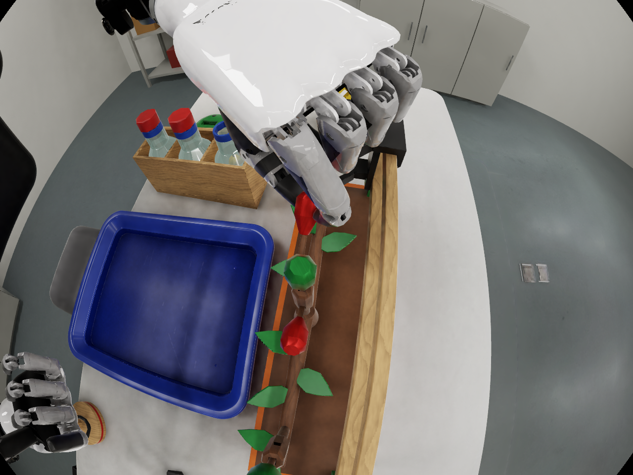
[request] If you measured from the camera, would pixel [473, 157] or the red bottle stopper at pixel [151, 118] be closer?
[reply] The red bottle stopper at pixel [151, 118].
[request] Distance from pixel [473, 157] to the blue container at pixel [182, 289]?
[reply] 171.9 cm.
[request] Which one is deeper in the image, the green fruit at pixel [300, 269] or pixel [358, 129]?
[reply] The green fruit at pixel [300, 269].
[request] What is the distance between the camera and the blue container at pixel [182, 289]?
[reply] 29.8 cm.
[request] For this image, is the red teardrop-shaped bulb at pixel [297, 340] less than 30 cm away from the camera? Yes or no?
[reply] Yes.
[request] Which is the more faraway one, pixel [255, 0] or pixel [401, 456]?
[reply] Pixel [401, 456].
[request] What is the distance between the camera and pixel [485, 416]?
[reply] 22.8 cm.
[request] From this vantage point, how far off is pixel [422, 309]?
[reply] 29.5 cm.
